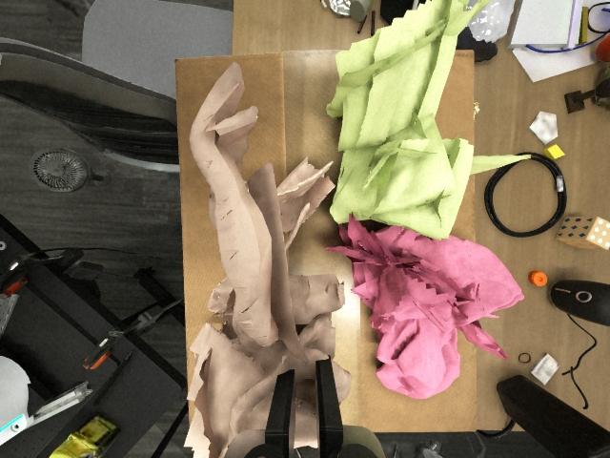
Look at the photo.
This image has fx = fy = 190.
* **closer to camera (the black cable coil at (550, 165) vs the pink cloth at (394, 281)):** pink cloth
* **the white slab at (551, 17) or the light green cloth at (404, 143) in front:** light green cloth
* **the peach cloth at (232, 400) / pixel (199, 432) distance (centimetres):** 3
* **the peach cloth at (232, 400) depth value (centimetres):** 8
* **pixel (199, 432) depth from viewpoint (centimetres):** 9
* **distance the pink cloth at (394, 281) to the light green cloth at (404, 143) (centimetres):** 13
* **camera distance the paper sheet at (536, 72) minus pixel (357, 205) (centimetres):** 29
